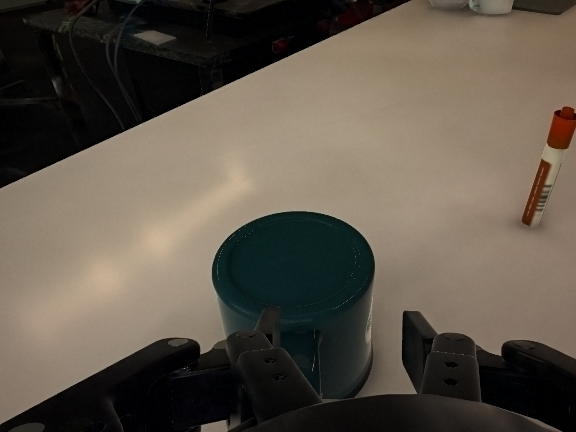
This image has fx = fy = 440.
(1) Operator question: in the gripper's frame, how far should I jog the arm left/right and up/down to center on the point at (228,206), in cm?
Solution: left by 10.5 cm, up by 4.4 cm
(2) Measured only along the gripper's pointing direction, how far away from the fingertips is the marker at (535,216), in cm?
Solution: 24.5 cm
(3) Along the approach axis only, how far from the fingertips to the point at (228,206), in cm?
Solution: 29.4 cm
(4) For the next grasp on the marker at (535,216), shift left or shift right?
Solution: right
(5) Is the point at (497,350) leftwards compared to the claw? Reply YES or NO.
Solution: NO
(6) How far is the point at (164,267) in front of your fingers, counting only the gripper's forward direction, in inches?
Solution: 8.6 in
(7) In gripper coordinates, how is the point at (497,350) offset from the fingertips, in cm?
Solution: right by 12.1 cm, down by 5.7 cm, forward by 13.9 cm
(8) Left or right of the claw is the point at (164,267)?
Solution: left
